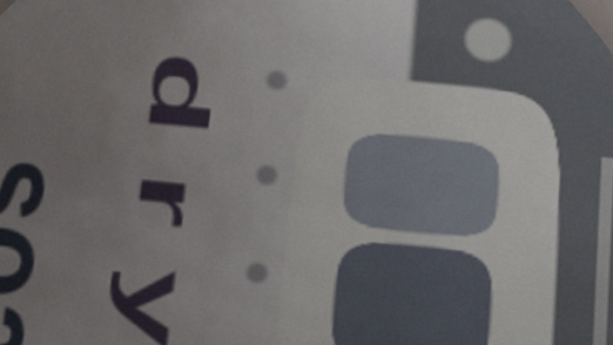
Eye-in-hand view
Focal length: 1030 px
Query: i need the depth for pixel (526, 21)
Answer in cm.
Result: In camera coordinates, pixel (526, 21) has a depth of 4.8 cm.
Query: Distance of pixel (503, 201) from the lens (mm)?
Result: In camera coordinates, pixel (503, 201) has a depth of 47 mm.
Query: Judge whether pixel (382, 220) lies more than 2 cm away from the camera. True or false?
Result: True
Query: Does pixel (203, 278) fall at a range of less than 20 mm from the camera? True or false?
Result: False
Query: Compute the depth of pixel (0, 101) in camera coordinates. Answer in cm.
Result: The z-distance from the camera to pixel (0, 101) is 4.7 cm.
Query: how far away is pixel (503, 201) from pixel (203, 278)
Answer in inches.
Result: The distance from pixel (203, 278) to pixel (503, 201) is 0.5 in.
